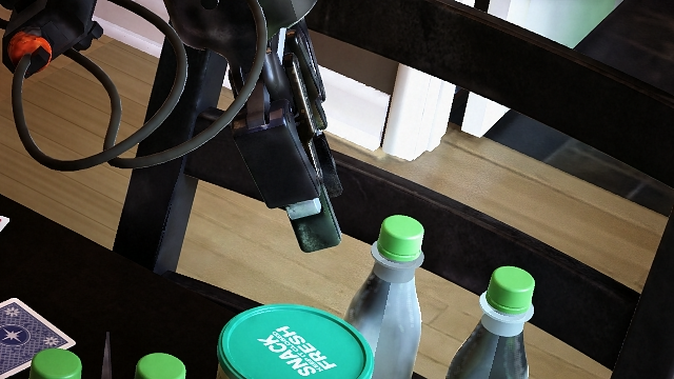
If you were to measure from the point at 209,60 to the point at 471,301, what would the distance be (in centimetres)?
143.5

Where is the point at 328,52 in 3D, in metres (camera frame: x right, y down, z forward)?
(-0.014, -0.222, 2.918)

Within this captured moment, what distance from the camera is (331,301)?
2.553 metres

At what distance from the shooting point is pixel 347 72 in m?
2.915

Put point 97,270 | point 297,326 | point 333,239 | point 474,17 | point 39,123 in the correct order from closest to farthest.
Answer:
point 333,239 < point 297,326 < point 474,17 < point 97,270 < point 39,123

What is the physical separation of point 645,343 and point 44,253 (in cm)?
42.1

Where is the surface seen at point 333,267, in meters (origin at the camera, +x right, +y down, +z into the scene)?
(-0.005, 0.114, 2.625)

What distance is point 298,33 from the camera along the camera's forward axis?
92.0cm

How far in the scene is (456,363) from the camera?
3.485 ft

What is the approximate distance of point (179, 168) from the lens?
1.255 metres

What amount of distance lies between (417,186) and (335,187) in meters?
0.248

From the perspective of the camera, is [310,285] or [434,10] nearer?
[434,10]

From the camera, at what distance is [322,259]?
263.9 cm

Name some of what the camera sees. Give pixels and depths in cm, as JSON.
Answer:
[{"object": "green-capped bottle", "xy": [509, 295], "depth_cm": 102.7}]

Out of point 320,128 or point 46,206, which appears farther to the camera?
point 46,206

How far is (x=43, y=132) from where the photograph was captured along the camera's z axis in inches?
110.46

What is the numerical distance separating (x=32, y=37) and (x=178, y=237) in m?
0.494

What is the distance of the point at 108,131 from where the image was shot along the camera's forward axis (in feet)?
2.542
